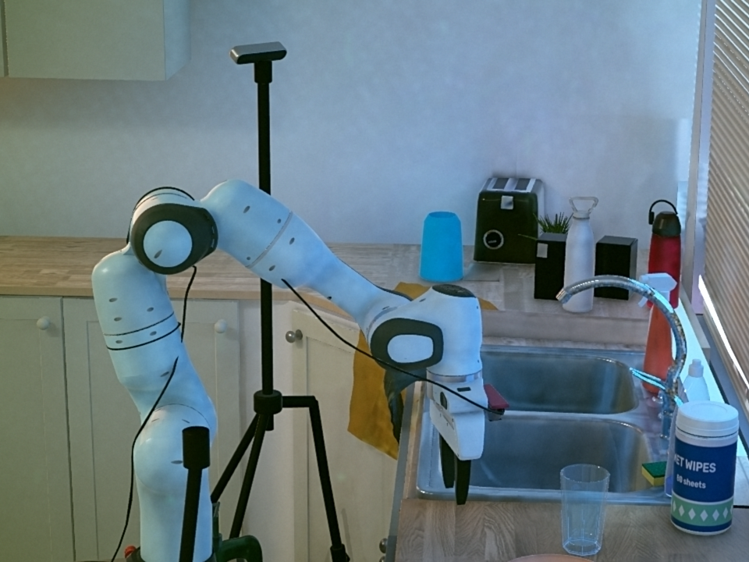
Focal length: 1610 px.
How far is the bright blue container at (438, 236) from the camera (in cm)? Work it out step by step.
Real size ≈ 18.9 cm
Edge pixels: (441, 211), (441, 281)
Size in the image = 281 - 211 = 70 px
Depth = focal length × real size / size in the image = 1610 × 18.9 / 70 = 434.7 cm
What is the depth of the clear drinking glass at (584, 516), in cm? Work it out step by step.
Real size ≈ 14.9 cm
Edge pixels: (584, 463), (584, 555)
Size in the image = 555 - 463 = 92 px
Depth = focal length × real size / size in the image = 1610 × 14.9 / 92 = 260.8 cm
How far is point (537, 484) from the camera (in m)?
3.227
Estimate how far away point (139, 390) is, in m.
2.461
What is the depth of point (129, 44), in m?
3.995
